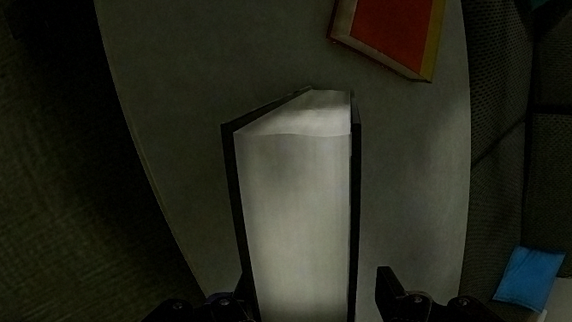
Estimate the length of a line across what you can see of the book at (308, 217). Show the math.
True size ≈ 4.8 cm
Endpoints: (233, 224), (360, 213)
Apparent size = √((360 − 233)² + (224 − 213)²) = 127 px
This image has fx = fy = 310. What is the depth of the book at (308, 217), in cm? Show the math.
Distance = focal length × true size ÷ apparent size = 310 × 4.8 ÷ 127 = 11.7 cm
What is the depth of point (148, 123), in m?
0.246
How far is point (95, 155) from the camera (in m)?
0.577
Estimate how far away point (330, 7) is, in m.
0.317
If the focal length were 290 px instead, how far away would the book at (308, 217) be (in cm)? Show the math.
Distance = focal length × true size ÷ apparent size = 290 × 4.8 ÷ 127 = 11.0 cm
